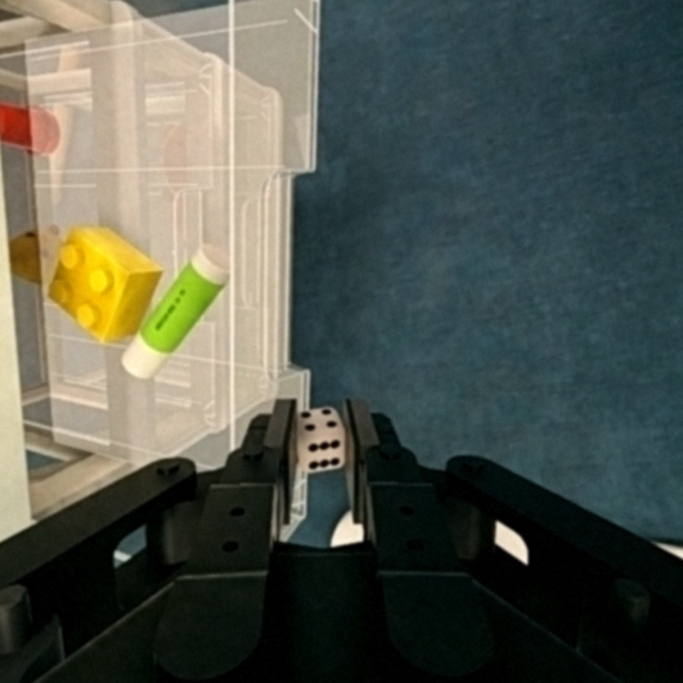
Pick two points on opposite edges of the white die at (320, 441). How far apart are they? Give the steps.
Physical size ≈ 2.0 cm
Edge pixels: (320, 409), (320, 470)
Apparent size = 470 − 409 = 61 px
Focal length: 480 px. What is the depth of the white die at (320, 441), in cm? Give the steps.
Depth = focal length × physical size ÷ apparent size = 480 × 2.0 ÷ 61 = 15.7 cm
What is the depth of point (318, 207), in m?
0.314
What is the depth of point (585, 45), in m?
0.244
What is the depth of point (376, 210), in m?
0.299
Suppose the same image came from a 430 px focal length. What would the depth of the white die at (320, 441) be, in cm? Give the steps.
Depth = focal length × physical size ÷ apparent size = 430 × 2.0 ÷ 61 = 14.1 cm
